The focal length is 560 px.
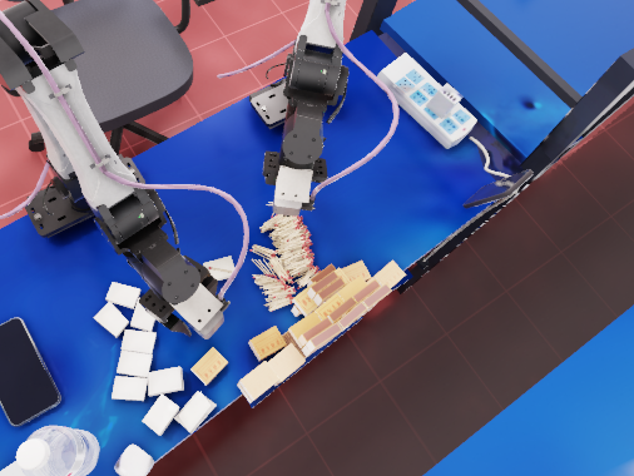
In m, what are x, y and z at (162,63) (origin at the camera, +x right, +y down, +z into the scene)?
(-0.475, -0.536, 1.641)

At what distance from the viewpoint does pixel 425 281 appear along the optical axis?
2.072 metres

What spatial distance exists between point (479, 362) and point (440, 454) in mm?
339

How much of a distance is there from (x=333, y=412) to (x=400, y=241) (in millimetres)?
950

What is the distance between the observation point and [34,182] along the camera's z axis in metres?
1.916

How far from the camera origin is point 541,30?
4.437ft

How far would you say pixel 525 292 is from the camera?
7.002 feet

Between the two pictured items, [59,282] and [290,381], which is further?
[290,381]

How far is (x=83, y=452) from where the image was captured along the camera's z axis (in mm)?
729

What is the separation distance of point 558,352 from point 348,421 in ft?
2.633

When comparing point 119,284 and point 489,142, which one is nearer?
point 119,284

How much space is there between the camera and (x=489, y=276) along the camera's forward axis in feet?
6.990

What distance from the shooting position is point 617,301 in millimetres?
2195

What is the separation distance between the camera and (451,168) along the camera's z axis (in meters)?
1.155

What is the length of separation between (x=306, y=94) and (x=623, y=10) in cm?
105.7

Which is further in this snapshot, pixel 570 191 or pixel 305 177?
pixel 570 191

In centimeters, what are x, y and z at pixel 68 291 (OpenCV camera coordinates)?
(-42.1, 9.0, 91.2)
